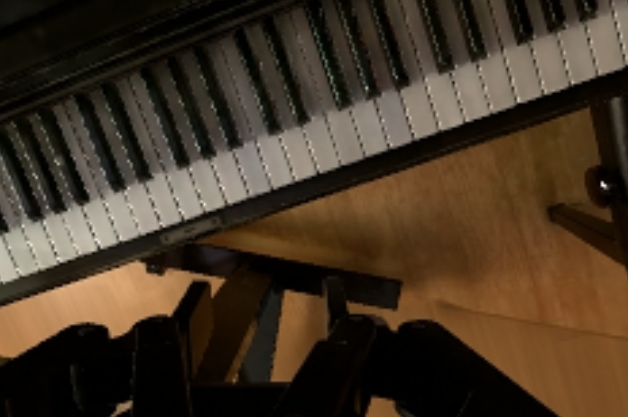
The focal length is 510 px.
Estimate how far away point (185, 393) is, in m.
0.109
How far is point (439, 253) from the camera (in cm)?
126.3
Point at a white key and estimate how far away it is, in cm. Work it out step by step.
Position in the image: (236, 185)
Opposite edges: (186, 54), (239, 199)
Size in the image = √((239 − 186)² + (199 − 54)²) = 154 px
True size ≈ 14.4 cm
Depth = focal length × true size / size in the image = 510 × 14.4 / 154 = 47.7 cm
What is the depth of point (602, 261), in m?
1.235
